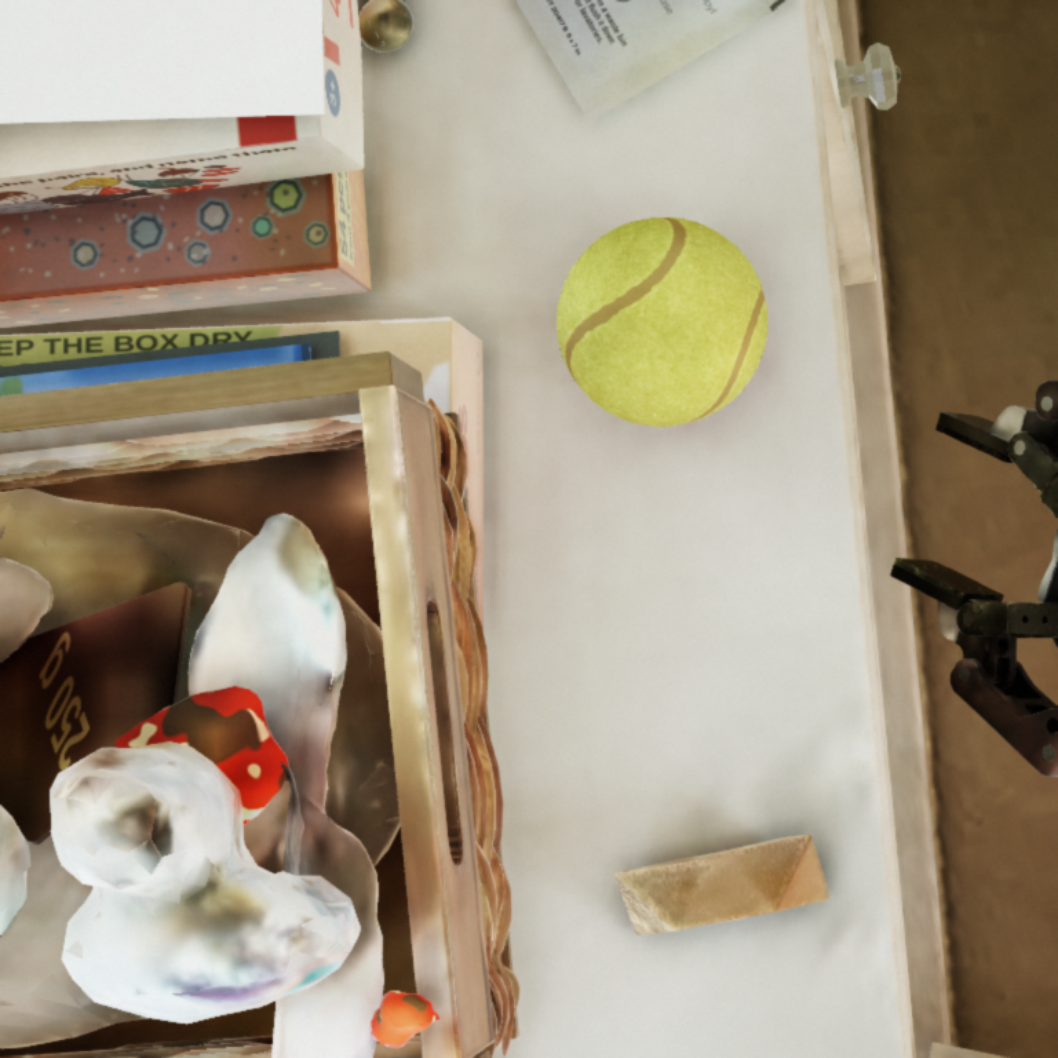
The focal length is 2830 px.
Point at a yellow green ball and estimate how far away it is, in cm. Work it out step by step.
Pixel: (664, 346)
Opposite edges: (556, 322), (768, 322)
Size in pixels = 768 − 556 = 212 px
Physical size ≈ 6.3 cm
Depth = focal length × physical size / size in pixels = 2830 × 6.3 / 212 = 84.1 cm
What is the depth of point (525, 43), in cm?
92.0
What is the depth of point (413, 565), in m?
0.727
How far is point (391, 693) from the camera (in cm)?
72.4
